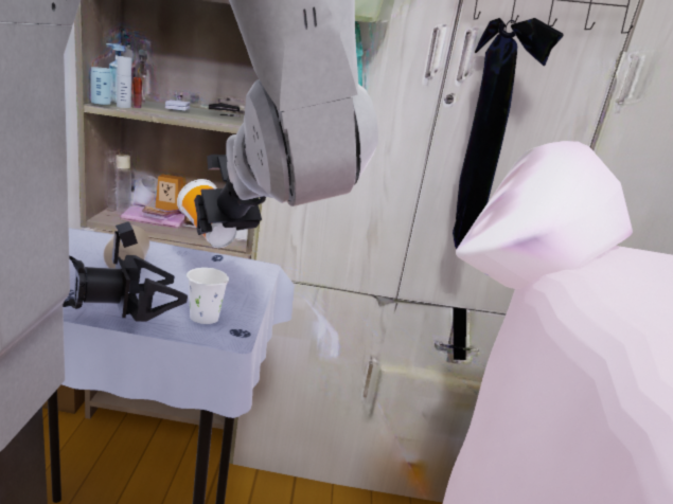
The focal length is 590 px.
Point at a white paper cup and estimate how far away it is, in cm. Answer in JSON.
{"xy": [208, 281], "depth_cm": 104.3}
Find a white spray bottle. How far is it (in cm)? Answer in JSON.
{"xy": [122, 78], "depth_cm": 152.0}
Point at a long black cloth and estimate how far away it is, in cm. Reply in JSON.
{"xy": [532, 36], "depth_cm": 115.3}
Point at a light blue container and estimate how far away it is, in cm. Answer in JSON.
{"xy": [99, 88], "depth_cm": 149.9}
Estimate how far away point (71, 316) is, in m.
0.977
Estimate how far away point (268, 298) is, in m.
1.146
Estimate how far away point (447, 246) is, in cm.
147.1
